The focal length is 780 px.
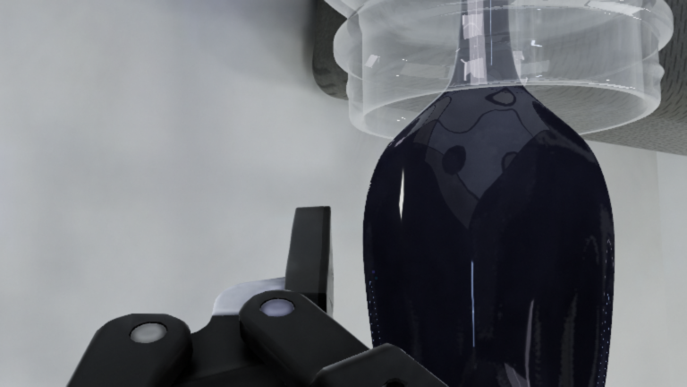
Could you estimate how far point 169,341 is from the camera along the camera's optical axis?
110 mm

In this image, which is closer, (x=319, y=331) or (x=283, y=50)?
(x=319, y=331)

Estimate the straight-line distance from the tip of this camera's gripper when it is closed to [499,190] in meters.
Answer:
0.010

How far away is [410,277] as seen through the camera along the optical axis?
0.579 feet

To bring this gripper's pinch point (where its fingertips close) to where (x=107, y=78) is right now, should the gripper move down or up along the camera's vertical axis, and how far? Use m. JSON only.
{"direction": "up", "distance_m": 0.092}

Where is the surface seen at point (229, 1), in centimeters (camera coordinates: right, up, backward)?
(-9.5, 16.0, -65.1)

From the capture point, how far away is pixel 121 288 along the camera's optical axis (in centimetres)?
57.0

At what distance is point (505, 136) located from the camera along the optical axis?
0.172 meters

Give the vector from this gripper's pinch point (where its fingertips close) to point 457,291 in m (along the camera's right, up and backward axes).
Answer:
(-0.009, -0.016, -0.009)

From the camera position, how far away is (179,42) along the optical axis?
2.029 feet

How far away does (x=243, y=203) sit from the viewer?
641 millimetres

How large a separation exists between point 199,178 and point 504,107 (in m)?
0.474

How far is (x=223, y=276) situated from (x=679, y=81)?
1.536 ft

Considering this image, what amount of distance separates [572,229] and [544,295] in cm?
1.6

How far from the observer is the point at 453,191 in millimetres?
177

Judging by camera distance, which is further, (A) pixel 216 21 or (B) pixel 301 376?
(A) pixel 216 21

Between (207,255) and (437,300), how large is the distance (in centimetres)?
45.6

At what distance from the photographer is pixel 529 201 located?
176 millimetres

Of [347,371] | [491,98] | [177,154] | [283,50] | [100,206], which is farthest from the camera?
[283,50]

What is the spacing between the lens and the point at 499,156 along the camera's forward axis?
174 mm

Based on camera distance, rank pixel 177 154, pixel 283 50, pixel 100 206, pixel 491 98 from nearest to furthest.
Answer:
pixel 491 98 < pixel 100 206 < pixel 177 154 < pixel 283 50

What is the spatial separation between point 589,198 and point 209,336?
9.1 centimetres

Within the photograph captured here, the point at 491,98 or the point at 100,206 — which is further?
the point at 100,206

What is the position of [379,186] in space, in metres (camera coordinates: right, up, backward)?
(0.008, 0.001, -0.169)

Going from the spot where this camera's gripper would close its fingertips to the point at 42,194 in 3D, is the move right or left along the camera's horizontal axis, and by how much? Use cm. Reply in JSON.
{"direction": "left", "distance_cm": 24.4}

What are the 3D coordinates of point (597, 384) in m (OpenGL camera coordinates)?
(0.054, -0.041, -0.166)

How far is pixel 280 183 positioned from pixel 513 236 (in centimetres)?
49.6
